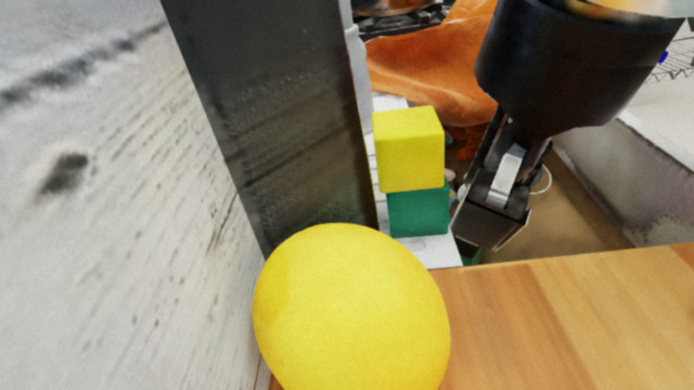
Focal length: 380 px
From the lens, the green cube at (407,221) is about 18.5 cm away.
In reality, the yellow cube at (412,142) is 2.9 cm wide.
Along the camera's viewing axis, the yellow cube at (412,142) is 15.9 cm out.
